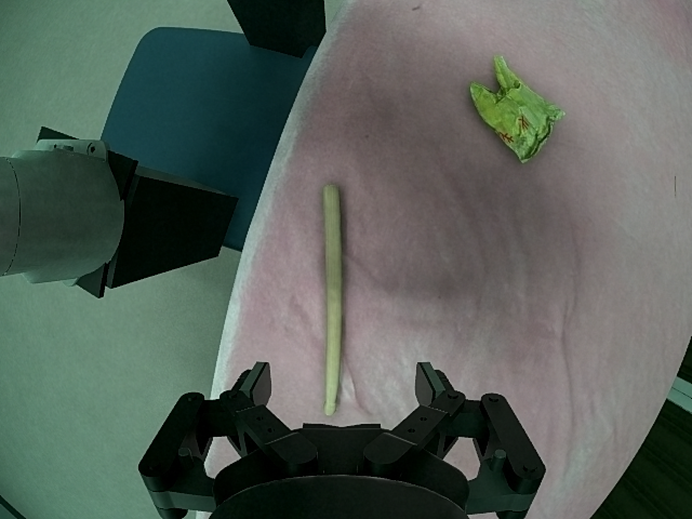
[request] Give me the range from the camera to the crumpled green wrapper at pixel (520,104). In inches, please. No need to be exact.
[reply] 11 in
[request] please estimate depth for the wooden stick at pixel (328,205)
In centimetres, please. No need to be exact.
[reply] 30 cm
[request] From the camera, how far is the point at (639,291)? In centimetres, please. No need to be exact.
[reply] 33 cm
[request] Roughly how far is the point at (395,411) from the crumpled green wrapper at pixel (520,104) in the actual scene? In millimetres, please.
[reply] 358 mm
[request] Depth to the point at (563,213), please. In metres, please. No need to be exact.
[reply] 0.32 m
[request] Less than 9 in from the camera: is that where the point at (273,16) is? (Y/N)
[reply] N
